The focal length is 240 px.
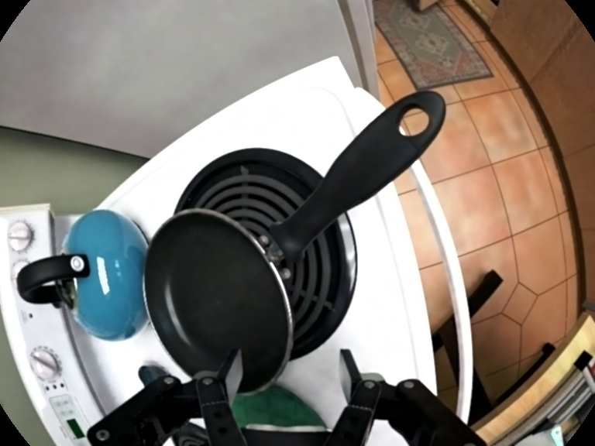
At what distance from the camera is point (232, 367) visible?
11.3 centimetres

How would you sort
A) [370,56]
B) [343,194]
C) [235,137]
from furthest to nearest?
[370,56] → [235,137] → [343,194]

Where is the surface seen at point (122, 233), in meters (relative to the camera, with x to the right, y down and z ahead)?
(-0.222, 0.013, 0.247)

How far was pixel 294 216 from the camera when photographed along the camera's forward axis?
0.515 feet

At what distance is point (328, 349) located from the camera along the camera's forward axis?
0.217 metres

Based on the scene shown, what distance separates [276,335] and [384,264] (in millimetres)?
127

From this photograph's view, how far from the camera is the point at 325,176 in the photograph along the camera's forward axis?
0.138 meters

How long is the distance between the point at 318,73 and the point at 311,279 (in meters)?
0.212

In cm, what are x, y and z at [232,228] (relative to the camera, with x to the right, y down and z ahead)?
(-6.5, 0.6, 23.5)

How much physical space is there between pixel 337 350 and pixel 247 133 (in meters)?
0.251

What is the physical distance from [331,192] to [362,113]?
4.68 inches

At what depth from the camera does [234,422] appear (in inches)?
2.48

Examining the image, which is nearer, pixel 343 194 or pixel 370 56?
pixel 343 194

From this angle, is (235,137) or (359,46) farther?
(359,46)

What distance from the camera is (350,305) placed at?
0.212 m

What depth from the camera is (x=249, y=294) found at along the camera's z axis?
0.766 ft

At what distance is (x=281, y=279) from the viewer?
0.186 meters
